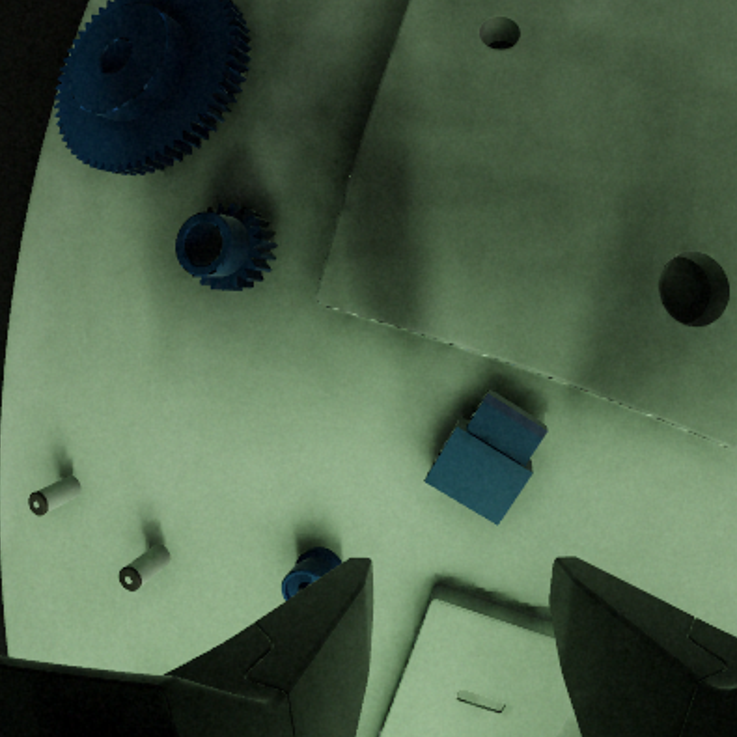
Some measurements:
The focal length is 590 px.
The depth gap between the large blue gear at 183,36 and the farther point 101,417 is 0.031 m.
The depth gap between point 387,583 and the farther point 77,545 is 0.026 m.
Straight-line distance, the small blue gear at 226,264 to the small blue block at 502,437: 0.076 m.
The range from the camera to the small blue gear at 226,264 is 0.138 m.
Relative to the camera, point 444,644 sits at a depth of 0.146 m.
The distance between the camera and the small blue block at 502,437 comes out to 0.135 m.
